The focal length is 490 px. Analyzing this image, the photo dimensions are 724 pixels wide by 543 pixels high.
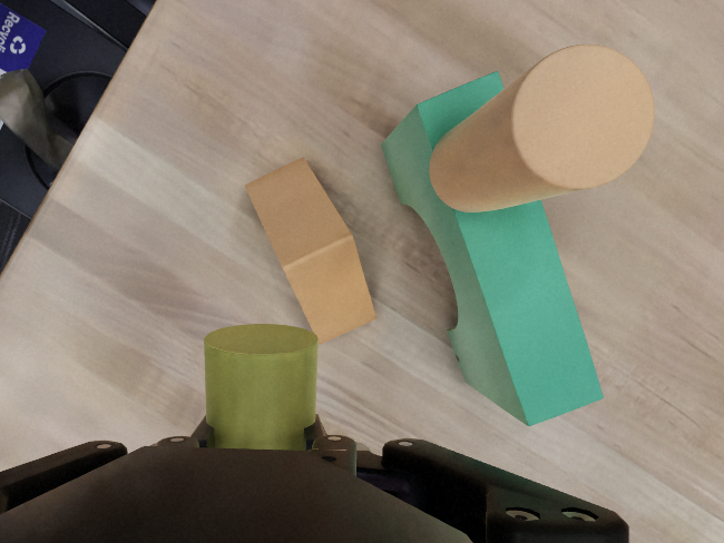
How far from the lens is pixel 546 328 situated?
0.755 feet

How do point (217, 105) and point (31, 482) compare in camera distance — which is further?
point (217, 105)

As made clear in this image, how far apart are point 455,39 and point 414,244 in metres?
0.12

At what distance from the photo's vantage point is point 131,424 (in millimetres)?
271

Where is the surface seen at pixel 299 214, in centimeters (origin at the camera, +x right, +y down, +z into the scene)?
(-3.5, -2.9, 25.3)

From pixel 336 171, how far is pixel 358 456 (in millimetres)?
188

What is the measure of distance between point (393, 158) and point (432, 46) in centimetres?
7.1

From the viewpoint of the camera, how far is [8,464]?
0.848ft

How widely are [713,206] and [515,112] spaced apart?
0.24m

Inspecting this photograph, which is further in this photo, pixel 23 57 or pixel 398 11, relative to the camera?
pixel 23 57

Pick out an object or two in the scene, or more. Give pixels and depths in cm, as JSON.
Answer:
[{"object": "orange triangular block", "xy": [325, 305], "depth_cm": 26.3}, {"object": "orange cylinder", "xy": [543, 114], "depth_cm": 14.4}, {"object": "green block", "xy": [525, 339], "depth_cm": 22.9}]

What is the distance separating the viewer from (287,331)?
0.17m

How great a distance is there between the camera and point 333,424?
0.29 metres

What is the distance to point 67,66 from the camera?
2.224 ft

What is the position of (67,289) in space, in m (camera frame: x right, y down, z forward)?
(-0.175, 0.011, 0.262)

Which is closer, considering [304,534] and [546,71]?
[304,534]

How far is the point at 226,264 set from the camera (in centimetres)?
27.8

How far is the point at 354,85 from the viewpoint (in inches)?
11.29
